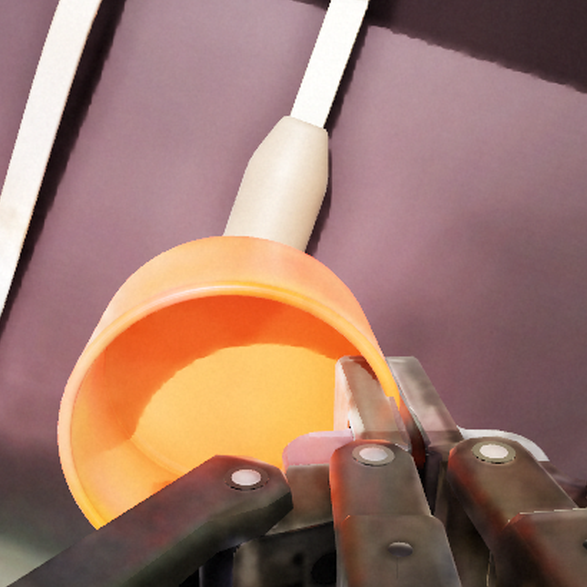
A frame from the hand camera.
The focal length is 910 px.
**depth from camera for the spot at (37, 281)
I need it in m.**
approx. 0.273 metres

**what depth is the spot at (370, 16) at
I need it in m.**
approx. 0.252 metres

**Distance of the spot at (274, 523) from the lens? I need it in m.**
approx. 0.115 metres

